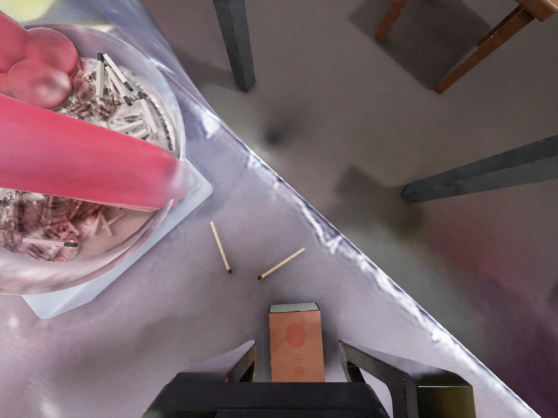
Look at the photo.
[request] If the end effector wanted to touch pixel <544, 176>, how should it shift along each of its own axes? Use inches. Tell me briefly.
[reply] 15.5 in to the right, 6.5 in up and 5.4 in forward from the fingertips.
[request] Relative to the gripper's current aim, how far over and up or down is pixel <552, 164>? Use inches. Tell me briefly.
[reply] Go 14.8 in to the right and 7.0 in up.
[request] right shift needed to reach pixel <549, 147>? Answer yes or no.
[reply] yes
[request] distance camera pixel <549, 147>
Use inches. Tell me briefly.
[reply] It's 10.6 in away.
[request] How far to go forward till I'm level with pixel <552, 164>? Use inches. Tell me briefly.
[reply] Roughly 4.5 in.
[request] Which vertical adjustment, up or down in the camera picture, aims the jaws straight at pixel <549, 147>? Tell me briefly.
[reply] It has to go up to point at pixel <549, 147>.
